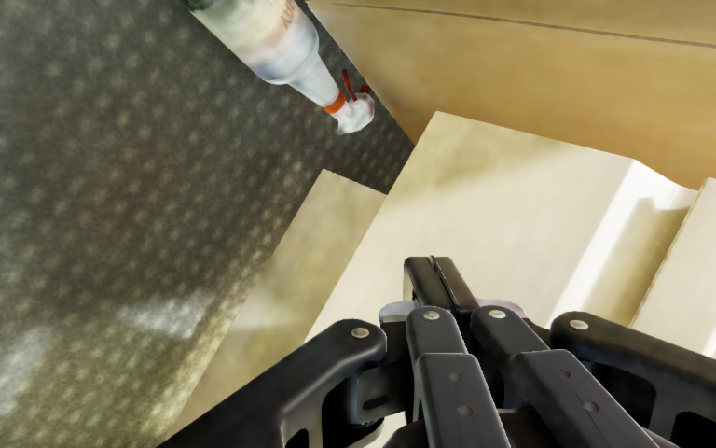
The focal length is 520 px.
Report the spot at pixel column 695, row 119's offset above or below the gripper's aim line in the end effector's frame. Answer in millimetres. Up: 27 mm.
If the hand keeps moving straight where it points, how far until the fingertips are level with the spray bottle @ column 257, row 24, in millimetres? 402 mm.
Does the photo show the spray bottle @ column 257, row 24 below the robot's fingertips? No.
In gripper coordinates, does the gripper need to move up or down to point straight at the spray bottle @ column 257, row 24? Up.
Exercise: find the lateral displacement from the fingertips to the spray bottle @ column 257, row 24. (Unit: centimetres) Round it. Left: 10 cm.
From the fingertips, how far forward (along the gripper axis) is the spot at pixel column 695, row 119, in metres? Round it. 0.17 m.
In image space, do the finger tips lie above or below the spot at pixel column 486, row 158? Below.
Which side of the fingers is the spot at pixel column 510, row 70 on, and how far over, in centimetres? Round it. Right: 11 cm.
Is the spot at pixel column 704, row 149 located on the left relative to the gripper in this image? No.
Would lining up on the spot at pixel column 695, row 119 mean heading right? Yes.
